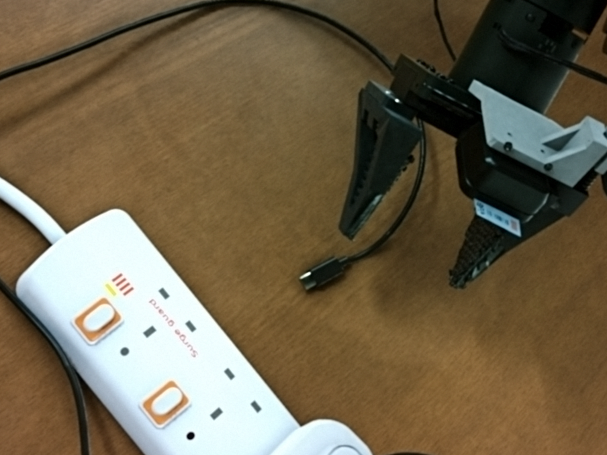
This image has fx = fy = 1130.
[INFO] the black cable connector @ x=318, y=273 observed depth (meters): 0.668
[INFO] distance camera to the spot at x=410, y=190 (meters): 0.733
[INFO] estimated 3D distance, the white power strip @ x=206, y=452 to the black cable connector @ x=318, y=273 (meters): 0.140
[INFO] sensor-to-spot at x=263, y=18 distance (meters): 0.731
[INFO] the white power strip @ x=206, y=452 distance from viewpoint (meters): 0.574
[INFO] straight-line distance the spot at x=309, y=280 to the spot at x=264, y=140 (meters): 0.093
